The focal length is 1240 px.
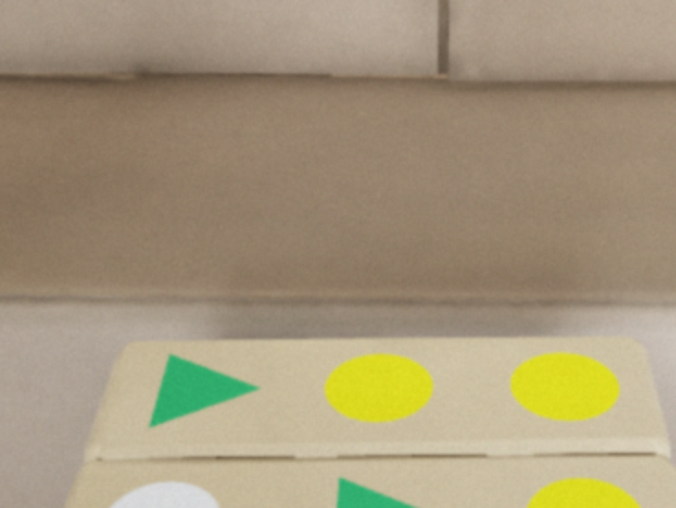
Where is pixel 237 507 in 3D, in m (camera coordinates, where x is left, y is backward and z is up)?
(0.009, -0.114, -0.023)

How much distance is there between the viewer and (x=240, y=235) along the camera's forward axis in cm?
23.2

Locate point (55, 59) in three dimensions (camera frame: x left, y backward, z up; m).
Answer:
(0.066, -0.296, 0.046)

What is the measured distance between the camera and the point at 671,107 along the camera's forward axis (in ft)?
0.910

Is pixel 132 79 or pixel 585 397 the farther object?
pixel 132 79

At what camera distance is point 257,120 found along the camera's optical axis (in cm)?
27.5

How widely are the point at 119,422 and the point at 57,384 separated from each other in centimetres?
9.2

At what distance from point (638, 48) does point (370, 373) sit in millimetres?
180

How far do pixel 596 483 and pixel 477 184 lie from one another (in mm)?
138

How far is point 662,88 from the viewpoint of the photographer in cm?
28.7

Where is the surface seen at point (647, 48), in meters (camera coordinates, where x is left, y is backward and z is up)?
(-0.072, -0.285, 0.048)

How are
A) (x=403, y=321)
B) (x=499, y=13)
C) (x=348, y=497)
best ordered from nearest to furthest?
(x=348, y=497)
(x=403, y=321)
(x=499, y=13)

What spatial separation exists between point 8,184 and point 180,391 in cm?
13.4

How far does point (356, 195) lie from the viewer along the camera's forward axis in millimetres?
244

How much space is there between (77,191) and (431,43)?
0.091 metres

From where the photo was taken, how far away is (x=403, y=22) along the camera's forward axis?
0.286 m

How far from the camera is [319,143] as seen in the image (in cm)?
26.4

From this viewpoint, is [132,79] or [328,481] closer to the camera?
[328,481]

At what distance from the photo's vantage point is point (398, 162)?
256 millimetres

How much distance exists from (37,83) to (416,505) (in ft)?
0.674

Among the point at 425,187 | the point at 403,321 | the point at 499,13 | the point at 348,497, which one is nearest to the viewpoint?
the point at 348,497

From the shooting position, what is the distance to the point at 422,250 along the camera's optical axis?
0.740ft

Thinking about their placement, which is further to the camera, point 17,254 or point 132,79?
point 132,79
